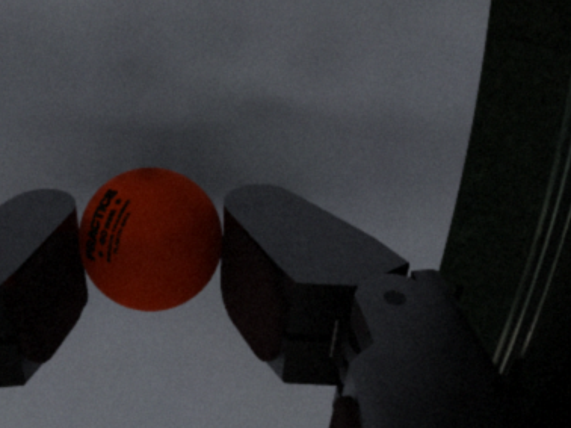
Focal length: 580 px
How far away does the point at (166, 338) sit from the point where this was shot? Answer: 23.7 cm
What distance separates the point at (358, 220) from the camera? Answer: 23.1 cm
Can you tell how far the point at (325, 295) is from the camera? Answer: 13.1 cm
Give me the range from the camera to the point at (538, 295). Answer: 110.6 cm
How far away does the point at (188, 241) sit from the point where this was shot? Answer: 14.3 cm
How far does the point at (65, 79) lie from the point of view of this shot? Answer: 18.9 cm
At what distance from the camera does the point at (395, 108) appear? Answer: 21.5 cm
